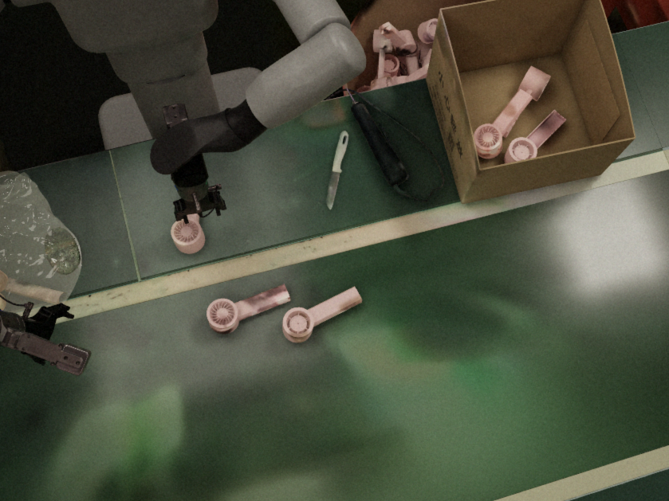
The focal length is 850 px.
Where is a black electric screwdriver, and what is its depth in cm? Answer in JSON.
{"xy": [392, 162], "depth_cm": 178.7}
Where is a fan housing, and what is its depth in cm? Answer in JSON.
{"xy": [534, 76], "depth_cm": 183.8}
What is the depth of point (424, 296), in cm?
175.6
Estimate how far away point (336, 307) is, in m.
1.695
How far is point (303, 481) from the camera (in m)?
1.633
